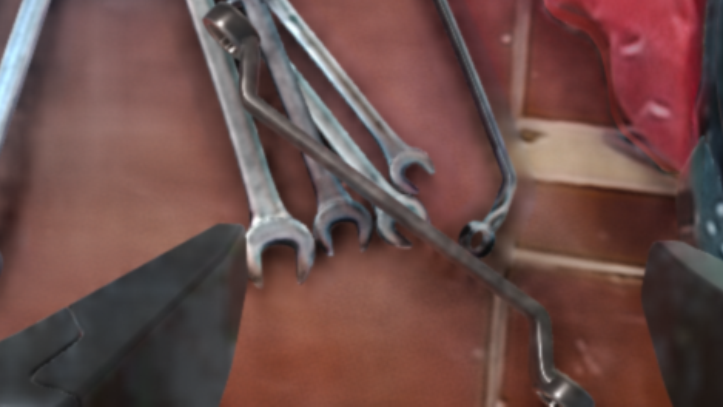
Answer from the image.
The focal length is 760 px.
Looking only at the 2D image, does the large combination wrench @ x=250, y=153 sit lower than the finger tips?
No.

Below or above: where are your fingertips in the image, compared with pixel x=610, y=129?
Below.

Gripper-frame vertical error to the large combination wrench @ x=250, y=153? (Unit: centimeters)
Down by 6.0 centimetres.

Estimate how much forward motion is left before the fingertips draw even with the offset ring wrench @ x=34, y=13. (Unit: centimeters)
Approximately 21.9 centimetres.

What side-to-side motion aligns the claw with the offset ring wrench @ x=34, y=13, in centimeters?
Left by 15.9 centimetres.

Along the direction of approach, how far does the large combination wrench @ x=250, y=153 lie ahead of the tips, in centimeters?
Approximately 19.3 centimetres.

